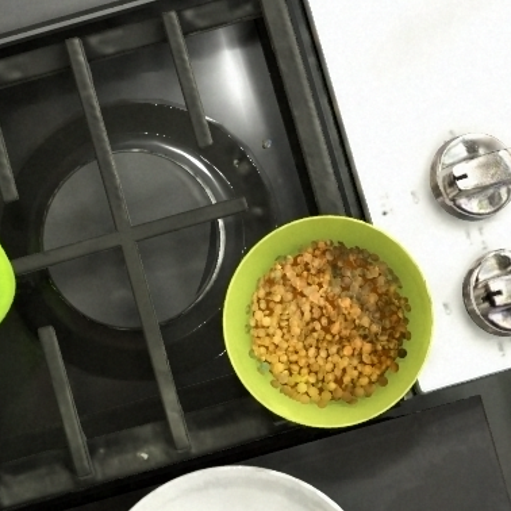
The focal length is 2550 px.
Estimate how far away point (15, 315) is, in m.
1.554
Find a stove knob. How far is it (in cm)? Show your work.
Location: (457, 180)
Edge pixels: (453, 216), (493, 136)
Span in the image = sqrt((493 - 453)^2 + (216 - 136)^2) = 89 px
Real span: about 5.3 cm
Depth = focal length * real span / span in the image = 2550 * 5.3 / 89 = 151.9 cm
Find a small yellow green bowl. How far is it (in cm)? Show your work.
Location: (421, 344)
Edge pixels: (223, 321), (433, 321)
Span in the image = 433 - 223 = 210 px
Real span: about 11.9 cm
Depth = focal length * real span / span in the image = 2550 * 11.9 / 210 = 144.5 cm
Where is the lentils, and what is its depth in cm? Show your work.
Location: (273, 319)
Edge pixels: (266, 362), (281, 296)
Span in the image = sqrt((281 - 266)^2 + (362 - 296)^2) = 68 px
Real span: about 3.9 cm
Depth = focal length * real span / span in the image = 2550 * 3.9 / 68 = 146.2 cm
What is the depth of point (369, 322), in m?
1.466
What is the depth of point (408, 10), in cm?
153.6
